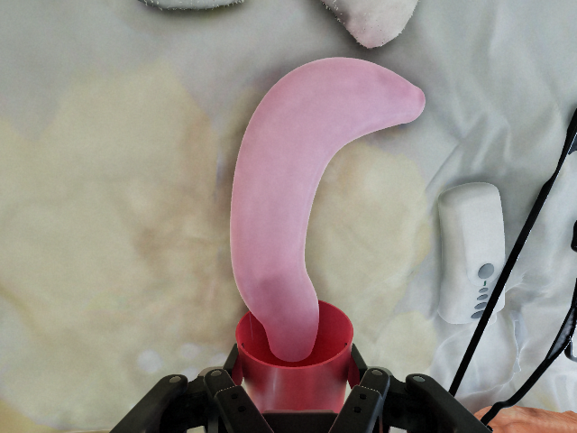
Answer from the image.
Q: What distance along the pointing axis separates the jaws from the white remote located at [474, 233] (cm)? Number only.
A: 3.3
Q: If the gripper were to line up with the white remote, would it shift left or right?
A: right
